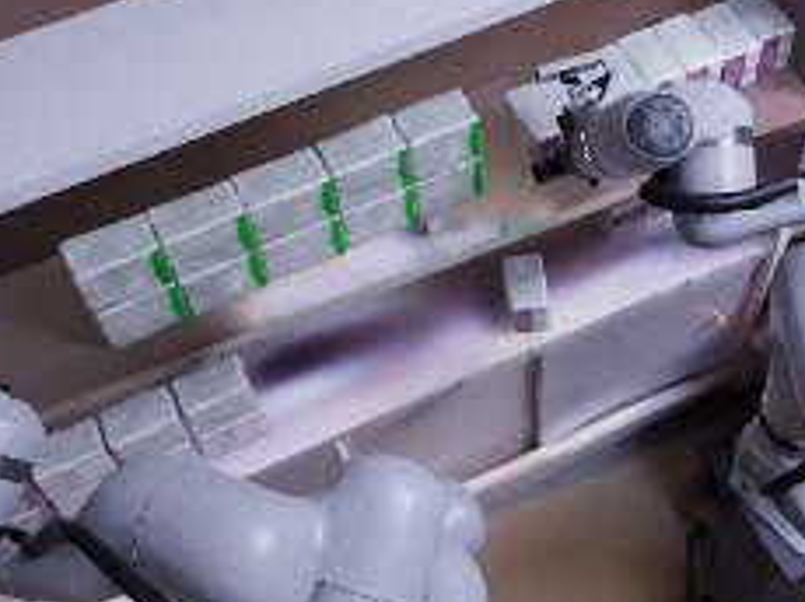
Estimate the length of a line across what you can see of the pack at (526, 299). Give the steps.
Real span ≈ 11.9 cm
Edge pixels: (520, 255), (531, 331)
Apparent span = √((531 − 520)² + (331 − 255)²) = 77 px
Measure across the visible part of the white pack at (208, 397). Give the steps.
Real span ≈ 10.1 cm
Edge pixels: (178, 412), (248, 380)
Apparent span = √((248 − 178)² + (412 − 380)²) = 77 px
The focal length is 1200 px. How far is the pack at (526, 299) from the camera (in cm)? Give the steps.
Distance from the camera = focal length × real span ÷ apparent span = 1200 × 11.9 ÷ 77 = 185.5 cm
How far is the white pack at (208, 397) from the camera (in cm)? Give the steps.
Distance from the camera = focal length × real span ÷ apparent span = 1200 × 10.1 ÷ 77 = 157.4 cm
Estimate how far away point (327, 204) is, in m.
1.455
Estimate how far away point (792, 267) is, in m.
1.478
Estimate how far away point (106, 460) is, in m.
1.626
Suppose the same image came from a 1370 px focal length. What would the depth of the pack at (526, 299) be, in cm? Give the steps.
Distance from the camera = focal length × real span ÷ apparent span = 1370 × 11.9 ÷ 77 = 211.7 cm
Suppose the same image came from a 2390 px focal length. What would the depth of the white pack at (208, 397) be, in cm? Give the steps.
Distance from the camera = focal length × real span ÷ apparent span = 2390 × 10.1 ÷ 77 = 313.5 cm
